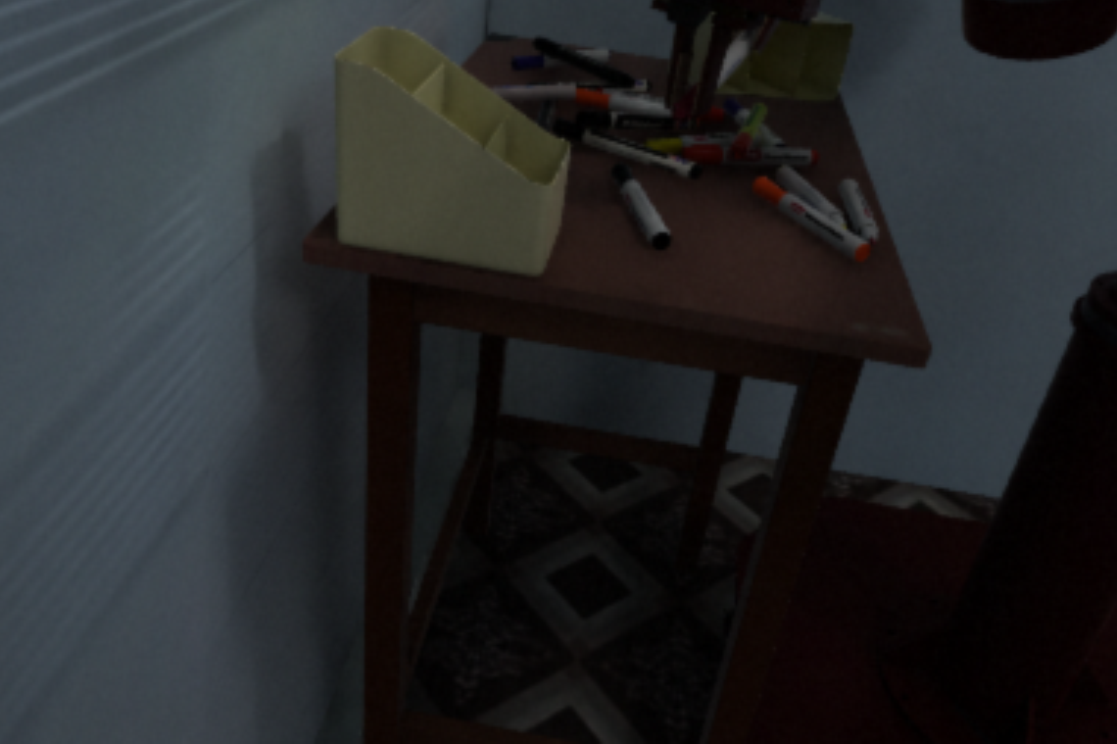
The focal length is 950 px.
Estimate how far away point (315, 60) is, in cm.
76.0
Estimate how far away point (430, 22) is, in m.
1.10
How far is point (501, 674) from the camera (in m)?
1.27
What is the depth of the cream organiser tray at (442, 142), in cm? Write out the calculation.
Real size ~ 15.3 cm
Opposite edges: (335, 130), (566, 169)
Apparent size = sqrt((566 - 335)**2 + (169 - 130)**2) = 234 px
Depth = focal length * real size / apparent size = 950 * 15.3 / 234 = 62.1 cm
